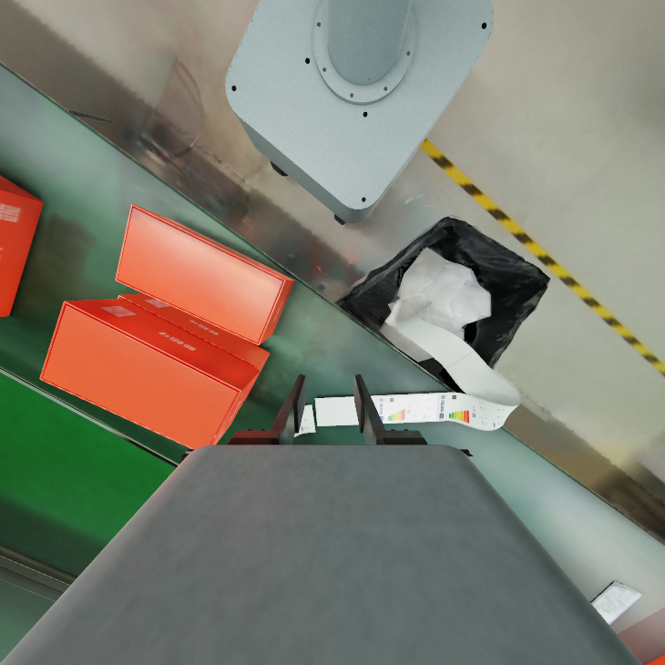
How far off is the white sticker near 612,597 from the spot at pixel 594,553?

14.4 cm

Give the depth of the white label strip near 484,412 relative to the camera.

29.4 cm

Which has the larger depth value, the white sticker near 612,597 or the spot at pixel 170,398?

The white sticker near 612,597

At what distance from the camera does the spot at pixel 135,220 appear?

22.3 cm

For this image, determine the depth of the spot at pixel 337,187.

58.1 cm

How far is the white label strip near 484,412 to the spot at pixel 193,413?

37.8 cm

